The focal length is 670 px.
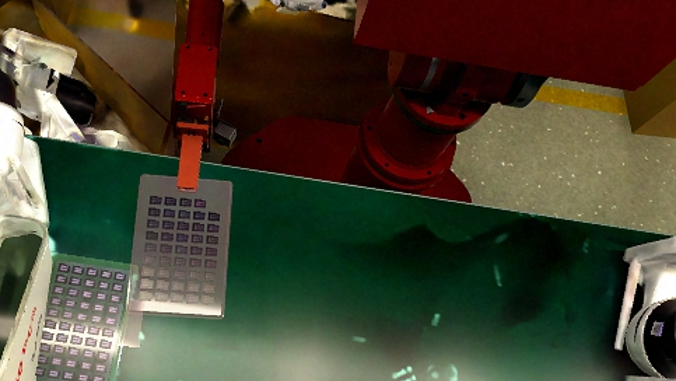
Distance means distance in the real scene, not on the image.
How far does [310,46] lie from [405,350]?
0.697m

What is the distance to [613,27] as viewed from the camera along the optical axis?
24.06 inches

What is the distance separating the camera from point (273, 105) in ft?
4.963

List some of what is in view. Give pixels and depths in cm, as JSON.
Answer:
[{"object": "white open container", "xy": [17, 259], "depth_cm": 80.0}, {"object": "card tray", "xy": [98, 325], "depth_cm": 78.3}]

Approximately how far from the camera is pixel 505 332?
89.0cm

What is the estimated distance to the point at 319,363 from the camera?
0.826 meters

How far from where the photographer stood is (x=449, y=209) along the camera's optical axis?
0.944 metres

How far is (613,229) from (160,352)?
64.7 centimetres

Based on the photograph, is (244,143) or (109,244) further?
(244,143)

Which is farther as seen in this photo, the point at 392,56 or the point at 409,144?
the point at 409,144

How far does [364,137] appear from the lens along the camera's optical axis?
96.5cm

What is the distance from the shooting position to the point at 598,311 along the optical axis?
3.039 ft

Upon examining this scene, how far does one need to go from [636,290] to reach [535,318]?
0.155 metres

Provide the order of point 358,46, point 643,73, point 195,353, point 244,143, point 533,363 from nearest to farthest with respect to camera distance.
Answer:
point 643,73 → point 195,353 → point 533,363 → point 358,46 → point 244,143

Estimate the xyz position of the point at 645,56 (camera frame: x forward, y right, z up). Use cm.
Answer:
(64.5, 27.7, 12.0)

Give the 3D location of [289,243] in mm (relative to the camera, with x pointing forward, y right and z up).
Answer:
(880, -65, -69)

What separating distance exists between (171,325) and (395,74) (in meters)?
0.402

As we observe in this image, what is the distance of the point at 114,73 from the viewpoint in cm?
120.0
